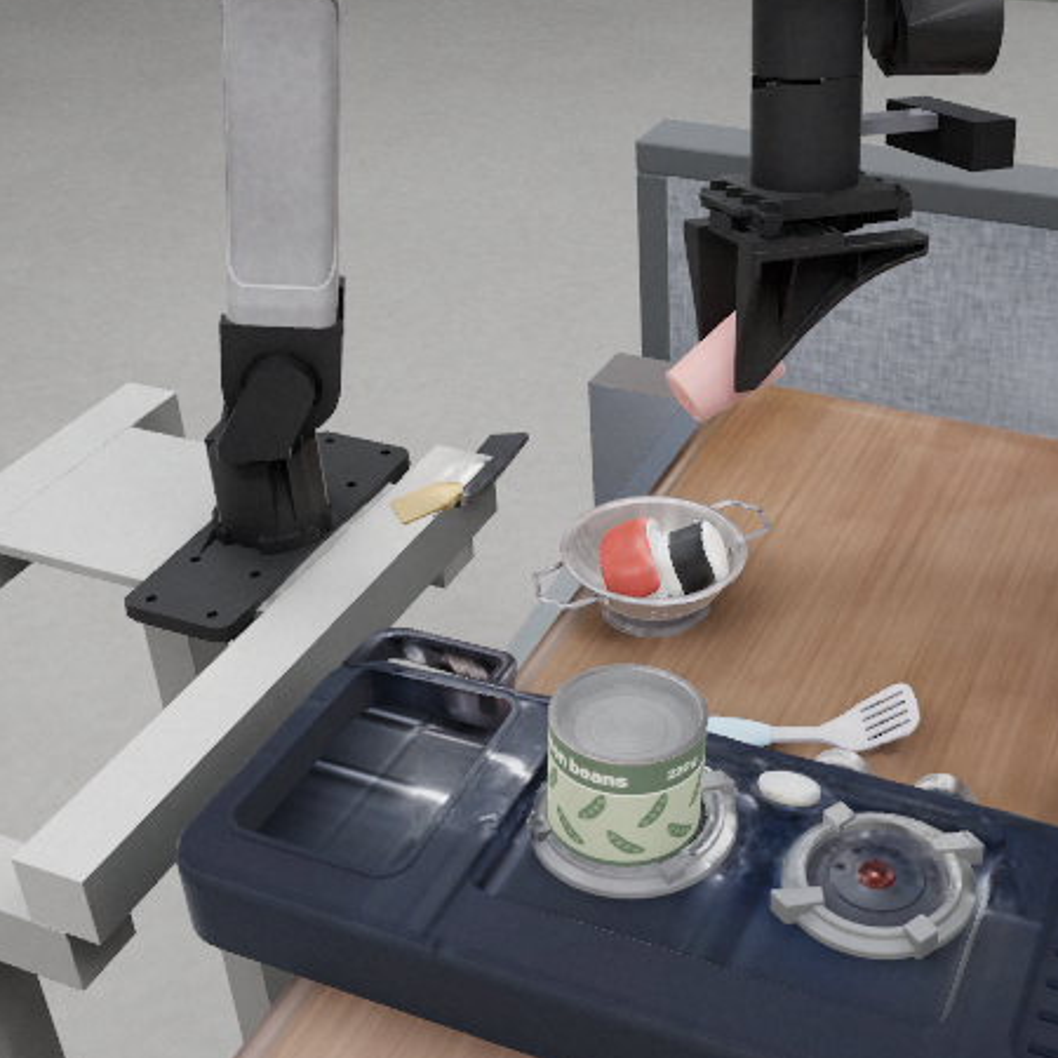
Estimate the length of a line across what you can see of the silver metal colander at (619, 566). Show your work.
Physical size: about 10.1 cm
Endpoints: (547, 566), (742, 566)
Size in the image = 742 - 547 = 195 px
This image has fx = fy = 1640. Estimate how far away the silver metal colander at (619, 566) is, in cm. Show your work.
Depth = focal length * physical size / size in the image = 1640 * 10.1 / 195 = 84.9 cm
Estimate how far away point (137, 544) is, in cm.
94.3
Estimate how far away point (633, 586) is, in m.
0.844
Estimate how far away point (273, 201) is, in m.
0.819
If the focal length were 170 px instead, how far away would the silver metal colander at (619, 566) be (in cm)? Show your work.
Depth = focal length * physical size / size in the image = 170 * 10.1 / 195 = 8.8 cm
